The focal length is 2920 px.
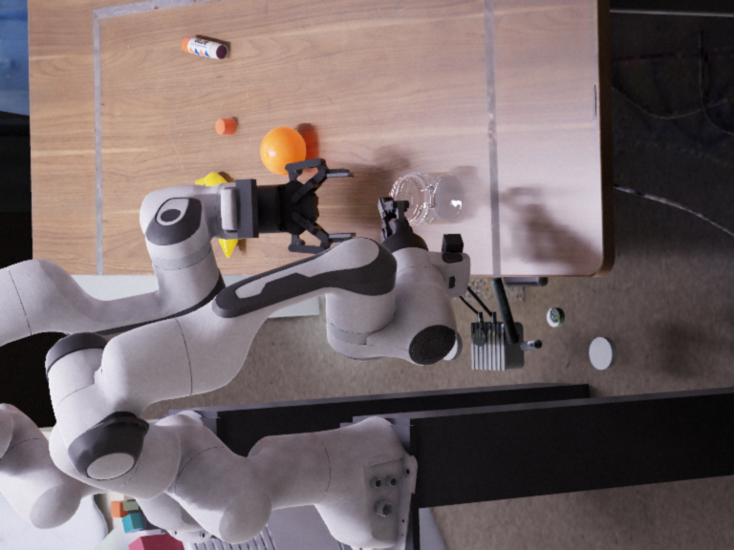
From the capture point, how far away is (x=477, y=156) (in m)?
4.37

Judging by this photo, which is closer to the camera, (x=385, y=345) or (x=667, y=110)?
(x=385, y=345)

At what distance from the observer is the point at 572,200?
421.3cm

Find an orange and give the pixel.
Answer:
[276,147]

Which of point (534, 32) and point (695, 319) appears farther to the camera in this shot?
point (695, 319)

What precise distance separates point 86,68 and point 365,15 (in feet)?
2.56

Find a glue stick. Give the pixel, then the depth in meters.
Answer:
[209,52], 4.838 meters

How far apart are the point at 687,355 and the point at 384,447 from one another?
37.25 inches

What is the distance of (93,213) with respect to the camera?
16.938 ft

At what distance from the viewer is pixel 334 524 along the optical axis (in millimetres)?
4510

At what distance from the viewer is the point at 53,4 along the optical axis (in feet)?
17.20

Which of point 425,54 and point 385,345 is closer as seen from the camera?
point 385,345

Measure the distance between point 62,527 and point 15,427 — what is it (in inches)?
46.21

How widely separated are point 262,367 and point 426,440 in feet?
5.65

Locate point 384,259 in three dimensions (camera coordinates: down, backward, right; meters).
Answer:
(-0.022, -4.022, 0.024)

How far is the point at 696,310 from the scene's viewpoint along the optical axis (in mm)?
5231

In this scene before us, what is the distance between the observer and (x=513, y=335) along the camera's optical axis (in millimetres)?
5060

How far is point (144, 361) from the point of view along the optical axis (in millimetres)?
3982

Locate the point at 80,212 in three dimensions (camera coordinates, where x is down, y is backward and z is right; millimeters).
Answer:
(-111, -5193, -510)
